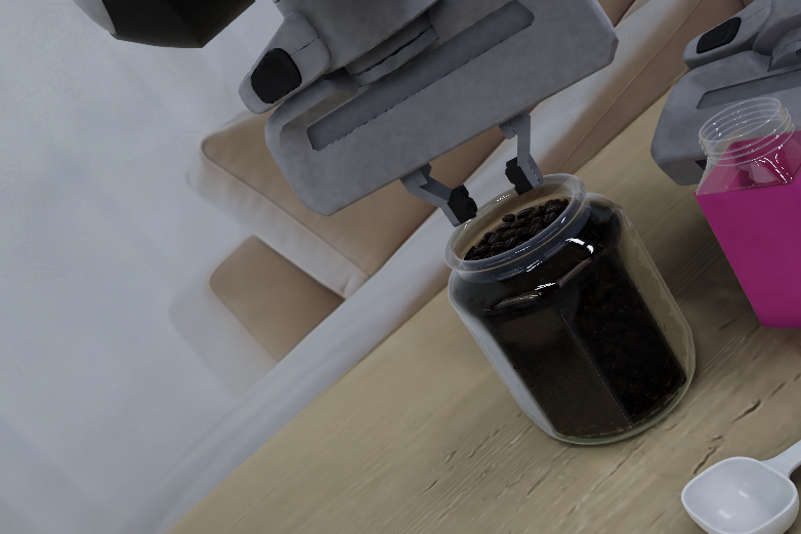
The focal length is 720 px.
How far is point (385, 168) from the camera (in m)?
0.422
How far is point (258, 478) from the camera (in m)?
0.646
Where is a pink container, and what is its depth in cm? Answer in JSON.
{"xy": [785, 213], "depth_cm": 38.5}
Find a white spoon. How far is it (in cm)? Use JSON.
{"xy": [732, 495], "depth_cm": 35.6}
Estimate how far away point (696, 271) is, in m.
0.529
